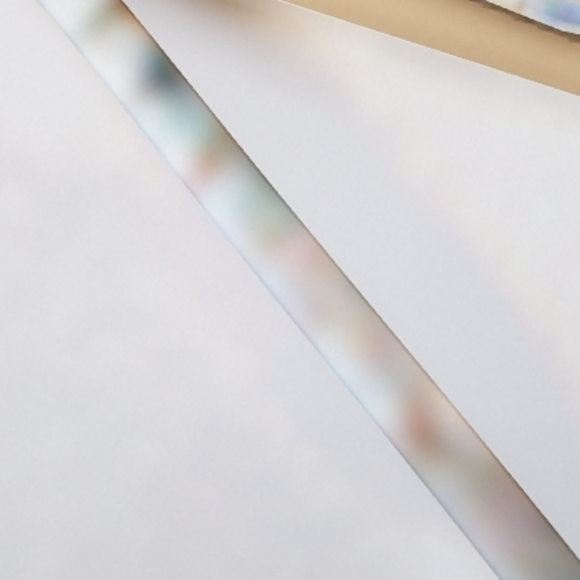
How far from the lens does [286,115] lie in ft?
0.46

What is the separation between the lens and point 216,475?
128 millimetres

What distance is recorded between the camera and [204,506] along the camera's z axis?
0.13 metres

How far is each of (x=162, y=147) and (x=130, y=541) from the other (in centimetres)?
5.1

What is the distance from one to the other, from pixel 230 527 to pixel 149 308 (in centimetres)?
3.0

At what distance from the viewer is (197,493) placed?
12.7 cm

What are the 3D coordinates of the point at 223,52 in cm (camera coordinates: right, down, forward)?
(-0.9, -3.2, 14.2)

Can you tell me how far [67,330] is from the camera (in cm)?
13.2

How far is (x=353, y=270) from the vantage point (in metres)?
0.14

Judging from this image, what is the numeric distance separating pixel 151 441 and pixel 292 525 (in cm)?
2.0

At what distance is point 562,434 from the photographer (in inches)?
5.11

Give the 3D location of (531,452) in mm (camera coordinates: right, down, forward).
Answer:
(30, 20, 129)

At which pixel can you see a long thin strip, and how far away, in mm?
(208, 149), 138 mm

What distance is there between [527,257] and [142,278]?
5.0 centimetres

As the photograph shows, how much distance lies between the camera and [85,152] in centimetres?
13.8
